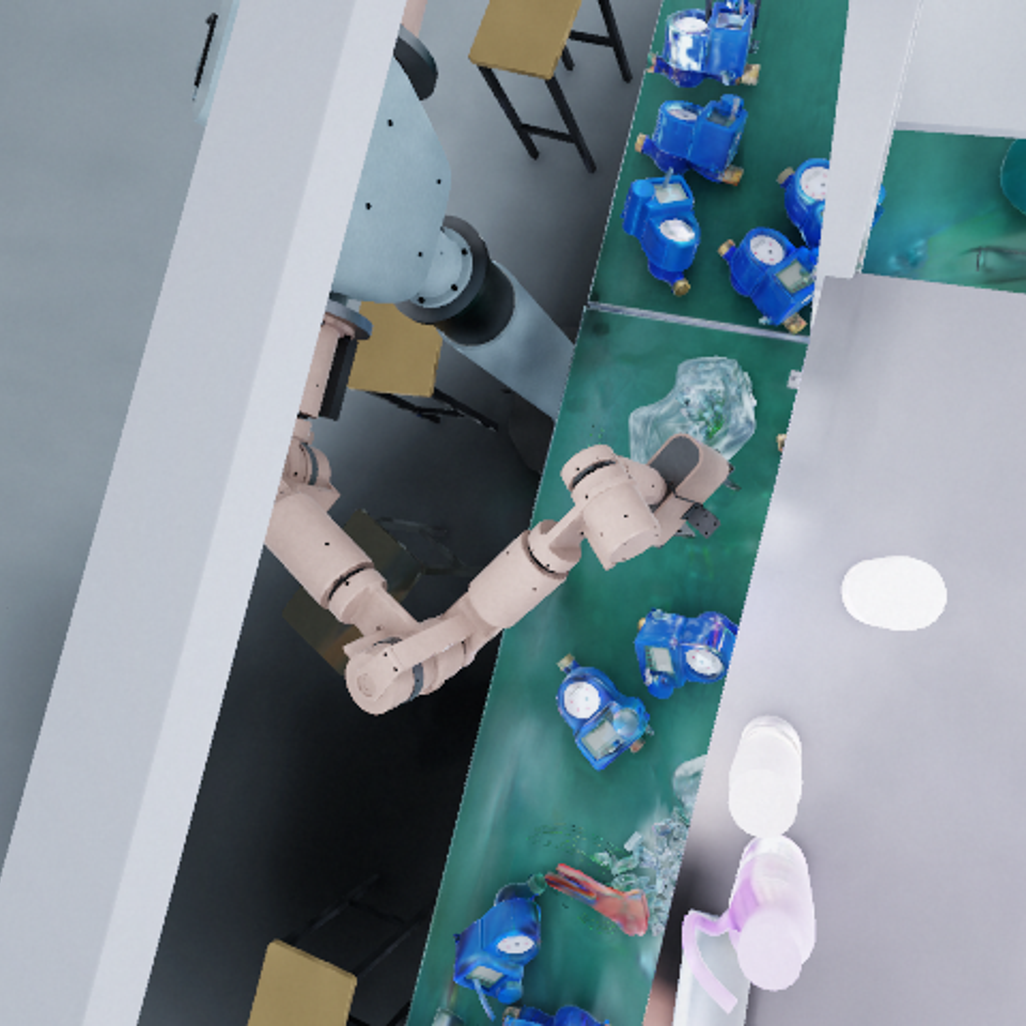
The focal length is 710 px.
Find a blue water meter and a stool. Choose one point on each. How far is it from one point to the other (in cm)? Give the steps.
Blue water meter: at (648, 201), depth ~ 119.8 cm
Stool: at (535, 26), depth ~ 178.2 cm
Offset across the image ~ 73.3 cm
Depth offset = 178.2 - 119.8 = 58.4 cm
Straight-line distance = sqrt(offset across the image**2 + depth offset**2) = sqrt(73.3**2 + 58.4**2) = 93.7 cm
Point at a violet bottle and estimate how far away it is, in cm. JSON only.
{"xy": [759, 907], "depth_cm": 58.2}
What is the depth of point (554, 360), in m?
1.546
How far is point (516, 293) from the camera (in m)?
1.321
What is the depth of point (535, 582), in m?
0.724
